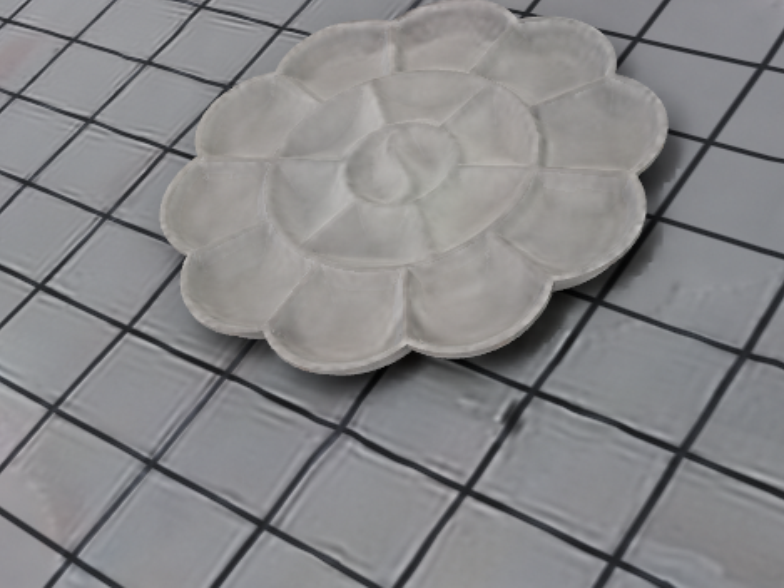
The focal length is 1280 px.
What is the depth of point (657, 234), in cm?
41.0
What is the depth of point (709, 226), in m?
0.41
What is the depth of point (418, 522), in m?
0.37
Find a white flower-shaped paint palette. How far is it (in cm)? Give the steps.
Position in the image: (443, 186)
Endpoints: (169, 241), (666, 132)
Size in pixels = sqrt((666 - 169)**2 + (241 - 132)**2) = 509 px
Physical size ~ 17.5 cm
Depth = focal length * physical size / size in pixels = 1280 * 17.5 / 509 = 44.0 cm
